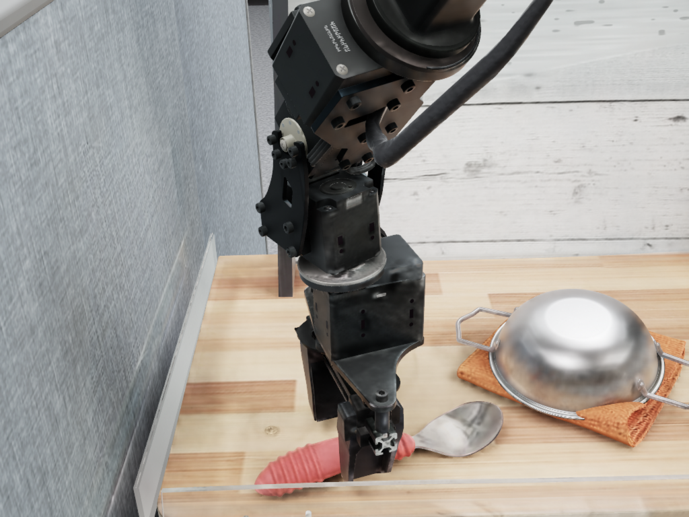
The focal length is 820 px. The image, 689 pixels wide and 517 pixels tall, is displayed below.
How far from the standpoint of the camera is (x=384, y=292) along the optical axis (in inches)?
14.43

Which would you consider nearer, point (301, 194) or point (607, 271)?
point (301, 194)

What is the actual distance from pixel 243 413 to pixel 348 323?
0.425 ft

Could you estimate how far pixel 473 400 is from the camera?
471mm

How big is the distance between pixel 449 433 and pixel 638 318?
129 mm

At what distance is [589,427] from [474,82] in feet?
0.897

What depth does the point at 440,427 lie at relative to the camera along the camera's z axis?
44.7 centimetres

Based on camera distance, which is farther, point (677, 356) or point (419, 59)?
point (677, 356)

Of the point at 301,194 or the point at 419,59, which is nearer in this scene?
the point at 419,59

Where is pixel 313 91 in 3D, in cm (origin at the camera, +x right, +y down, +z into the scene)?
(-1.0, -5.4, 26.6)

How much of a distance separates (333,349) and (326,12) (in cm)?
16.4

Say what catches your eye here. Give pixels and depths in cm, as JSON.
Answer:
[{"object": "silver metal pan", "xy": [616, 359], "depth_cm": 44.2}, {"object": "orange towel", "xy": [615, 419], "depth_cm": 43.3}, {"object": "spoon", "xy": [448, 435], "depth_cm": 44.3}]

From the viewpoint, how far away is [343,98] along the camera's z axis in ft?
0.851

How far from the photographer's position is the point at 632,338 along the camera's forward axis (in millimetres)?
452

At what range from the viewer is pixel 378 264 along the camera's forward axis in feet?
1.181

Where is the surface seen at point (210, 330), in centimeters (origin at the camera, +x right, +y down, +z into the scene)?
(-8.9, 4.7, 54.2)

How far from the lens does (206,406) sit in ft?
1.551

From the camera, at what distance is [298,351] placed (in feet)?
1.700
